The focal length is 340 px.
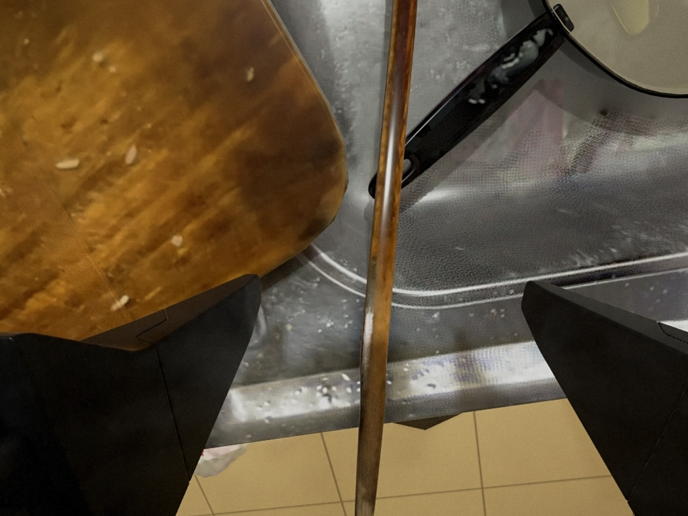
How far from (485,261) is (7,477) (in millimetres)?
207

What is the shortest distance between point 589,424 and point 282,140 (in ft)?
0.45

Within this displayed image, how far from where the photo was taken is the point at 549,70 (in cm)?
24.6

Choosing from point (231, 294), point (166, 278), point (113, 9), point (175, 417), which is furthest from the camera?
point (166, 278)

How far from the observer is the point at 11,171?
14.5 centimetres

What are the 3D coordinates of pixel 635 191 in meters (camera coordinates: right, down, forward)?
(0.211, -0.048, 0.247)

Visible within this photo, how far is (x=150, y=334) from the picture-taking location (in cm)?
6.6

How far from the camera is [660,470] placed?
66mm

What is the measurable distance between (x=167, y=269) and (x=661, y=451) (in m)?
0.18

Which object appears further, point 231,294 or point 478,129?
point 478,129

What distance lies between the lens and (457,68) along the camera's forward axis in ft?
0.81

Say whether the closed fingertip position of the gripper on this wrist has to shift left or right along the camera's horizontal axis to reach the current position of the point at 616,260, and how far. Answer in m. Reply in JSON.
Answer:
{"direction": "right", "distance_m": 0.128}

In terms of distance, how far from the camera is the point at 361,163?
0.891 feet

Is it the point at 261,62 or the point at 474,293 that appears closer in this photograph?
the point at 261,62

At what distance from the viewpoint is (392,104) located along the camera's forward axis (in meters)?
0.18

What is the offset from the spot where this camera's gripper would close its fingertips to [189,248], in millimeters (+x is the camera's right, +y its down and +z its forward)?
(-86, -16, 46)

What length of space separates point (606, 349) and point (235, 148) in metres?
0.14

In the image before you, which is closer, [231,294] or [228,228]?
[231,294]

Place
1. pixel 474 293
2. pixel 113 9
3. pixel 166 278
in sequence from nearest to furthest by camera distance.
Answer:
1. pixel 113 9
2. pixel 166 278
3. pixel 474 293

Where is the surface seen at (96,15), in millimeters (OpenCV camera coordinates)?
(-90, -88, 125)

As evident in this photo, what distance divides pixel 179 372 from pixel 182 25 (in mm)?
125

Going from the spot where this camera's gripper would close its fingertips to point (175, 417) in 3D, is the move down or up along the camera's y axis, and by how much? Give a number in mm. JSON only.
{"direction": "down", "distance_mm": 21}

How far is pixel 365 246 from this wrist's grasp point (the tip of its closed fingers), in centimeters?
12.1

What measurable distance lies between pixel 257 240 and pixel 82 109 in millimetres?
85

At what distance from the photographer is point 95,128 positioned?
13.9 cm

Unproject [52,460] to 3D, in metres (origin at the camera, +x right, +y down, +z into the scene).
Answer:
(-0.040, 0.028, 0.047)

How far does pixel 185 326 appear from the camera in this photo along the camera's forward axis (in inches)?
2.80
